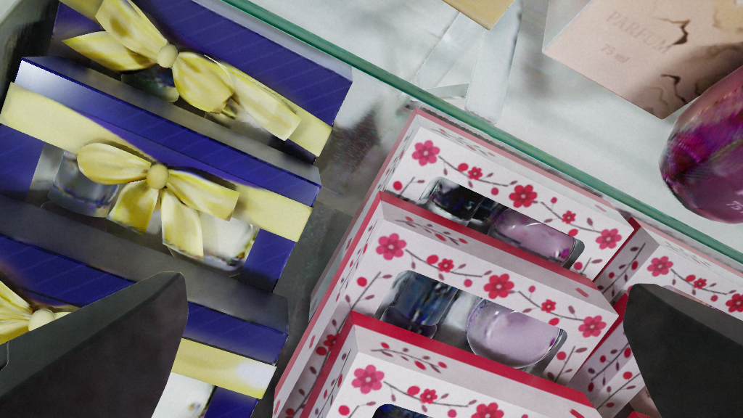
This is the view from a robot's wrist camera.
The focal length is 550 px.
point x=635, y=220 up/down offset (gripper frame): Down: 104 millimetres
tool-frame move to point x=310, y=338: Left: 48 millimetres / down: 154 millimetres / forward: 208 millimetres
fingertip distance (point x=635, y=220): 358 millimetres
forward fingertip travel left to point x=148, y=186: 181 millimetres
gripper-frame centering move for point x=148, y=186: Left: 126 millimetres / down: 40 millimetres
